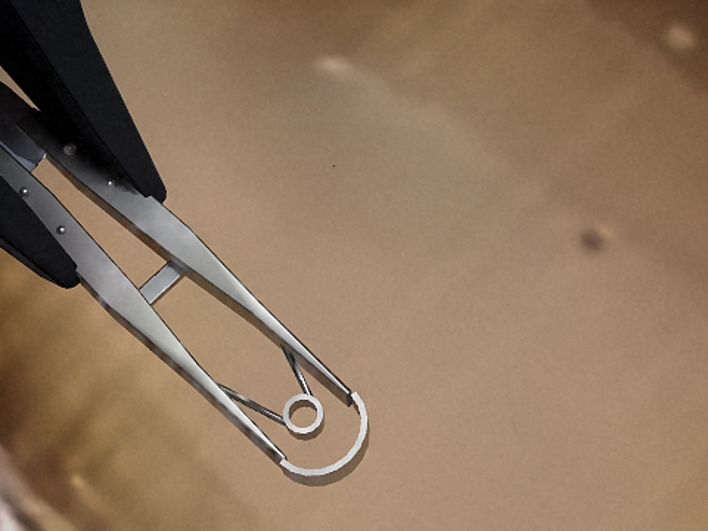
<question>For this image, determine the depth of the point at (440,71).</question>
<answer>48 cm</answer>
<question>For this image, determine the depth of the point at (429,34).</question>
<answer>48 cm</answer>
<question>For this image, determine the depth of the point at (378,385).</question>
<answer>46 cm</answer>
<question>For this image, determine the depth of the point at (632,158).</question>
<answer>47 cm</answer>
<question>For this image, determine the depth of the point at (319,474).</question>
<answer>37 cm</answer>
